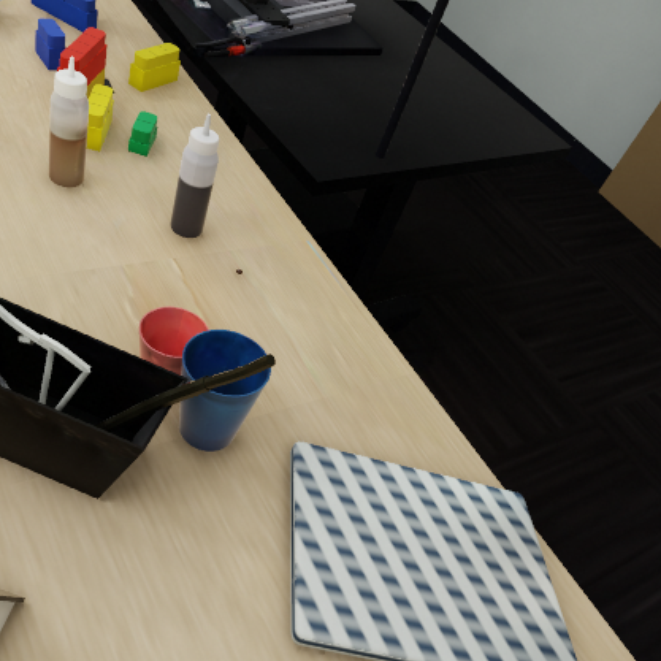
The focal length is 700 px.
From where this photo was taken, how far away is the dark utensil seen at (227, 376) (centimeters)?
59.4
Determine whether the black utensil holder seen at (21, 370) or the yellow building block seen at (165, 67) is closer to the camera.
black utensil holder
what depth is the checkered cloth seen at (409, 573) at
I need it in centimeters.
70.6
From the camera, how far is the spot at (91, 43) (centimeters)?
111.2
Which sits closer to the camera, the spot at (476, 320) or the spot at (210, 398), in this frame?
spot at (210, 398)
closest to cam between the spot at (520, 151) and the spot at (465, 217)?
spot at (520, 151)
